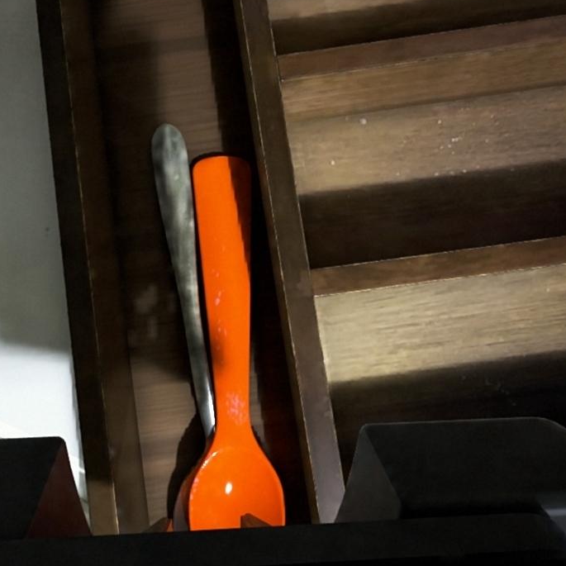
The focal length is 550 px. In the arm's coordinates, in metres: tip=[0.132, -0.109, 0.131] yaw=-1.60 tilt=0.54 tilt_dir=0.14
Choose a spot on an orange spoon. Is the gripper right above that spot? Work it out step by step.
Orange spoon: at (232, 456)
Where the gripper would land: (217, 477)
Error right in the picture ~ 0.006 m
Error up in the picture ~ 0.008 m
Picture right, in the arm's axes = (cos(yaw), sin(yaw)) = (cos(-1.60), sin(-1.60)) = (-0.029, -1.000)
Picture up, in the arm's axes = (-sin(yaw), cos(yaw)) = (1.000, -0.029)
Move = error right * picture right + error up * picture up = 0.006 * (-0.029, -1.000) + 0.008 * (1.000, -0.029) = (0.008, -0.006) m
Target = tip + move = (0.132, -0.109) + (0.008, -0.006) = (0.140, -0.115) m
Length of the move = sqrt(0.008**2 + (-0.006)**2) = 0.010 m
Lined up (within 0.02 m)? 0.010 < 0.02, so yes
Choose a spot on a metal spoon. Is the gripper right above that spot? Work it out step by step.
Metal spoon: at (184, 257)
Where the gripper would land: (217, 477)
Error right in the picture ~ -0.010 m
Error up in the picture ~ 0.080 m
Picture right, in the arm's axes = (cos(yaw), sin(yaw)) = (cos(-1.60), sin(-1.60)) = (-0.029, -1.000)
Picture up, in the arm's axes = (-sin(yaw), cos(yaw)) = (1.000, -0.029)
Move = error right * picture right + error up * picture up = -0.010 * (-0.029, -1.000) + 0.080 * (1.000, -0.029) = (0.080, 0.008) m
Target = tip + move = (0.132, -0.109) + (0.080, 0.008) = (0.212, -0.101) m
Length of the move = sqrt(0.080**2 + 0.008**2) = 0.080 m
Lined up (within 0.02 m)? 0.080 >= 0.02, so no
